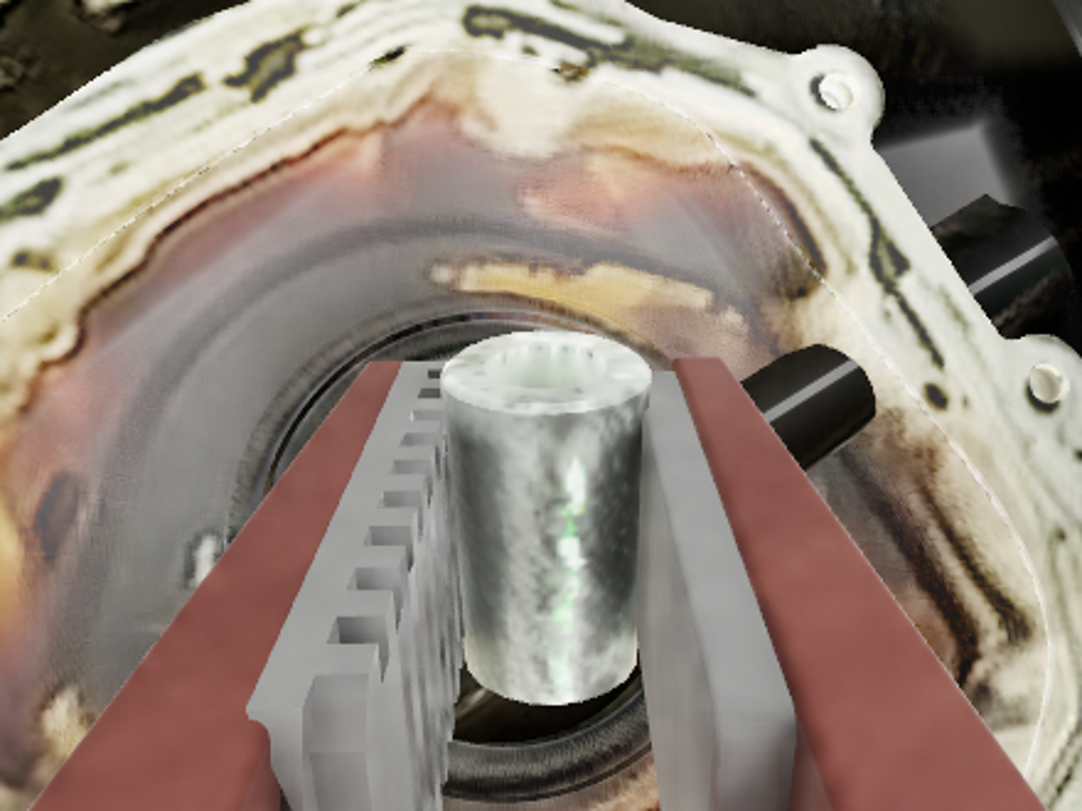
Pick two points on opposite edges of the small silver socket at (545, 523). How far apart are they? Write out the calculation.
Real size ≈ 2.7 cm
Endpoints: (545, 331), (545, 702)
Size in pixels = 702 - 331 = 371 px
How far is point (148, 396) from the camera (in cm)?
12.5
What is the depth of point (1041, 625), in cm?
14.6
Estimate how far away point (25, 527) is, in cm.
11.9
